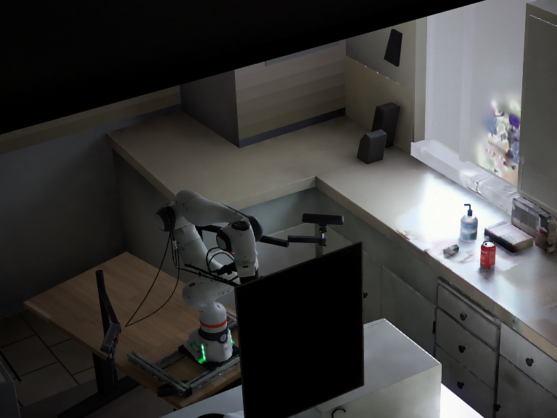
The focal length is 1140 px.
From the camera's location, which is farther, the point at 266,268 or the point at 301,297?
the point at 266,268

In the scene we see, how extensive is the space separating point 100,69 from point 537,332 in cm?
238.6

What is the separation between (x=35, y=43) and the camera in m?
3.16

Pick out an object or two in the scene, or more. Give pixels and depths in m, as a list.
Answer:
- can [489, 249]: 4.978 m
- small black block [370, 144]: 5.920 m
- upright rectangular block [545, 244]: 5.127 m
- hand soap bottle [465, 234]: 5.224 m
- flat rectangular slab [508, 238]: 5.175 m

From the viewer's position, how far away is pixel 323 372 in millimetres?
3755

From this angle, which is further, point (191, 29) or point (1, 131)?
point (191, 29)

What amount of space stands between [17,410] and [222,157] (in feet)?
6.68

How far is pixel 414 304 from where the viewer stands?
544.1 centimetres

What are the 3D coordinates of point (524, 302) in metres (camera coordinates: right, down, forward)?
(1.033, 0.394, 4.784)

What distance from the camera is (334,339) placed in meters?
3.72

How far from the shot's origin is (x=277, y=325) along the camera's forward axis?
3.56 meters

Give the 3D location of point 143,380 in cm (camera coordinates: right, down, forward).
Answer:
(-56.4, 71.6, 475.7)

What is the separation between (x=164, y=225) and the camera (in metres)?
4.54

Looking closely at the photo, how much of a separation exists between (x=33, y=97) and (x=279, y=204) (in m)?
3.15

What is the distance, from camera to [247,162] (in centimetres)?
607.3

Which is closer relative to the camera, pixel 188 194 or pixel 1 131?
pixel 1 131

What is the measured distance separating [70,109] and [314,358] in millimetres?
1303

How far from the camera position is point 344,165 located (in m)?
6.00
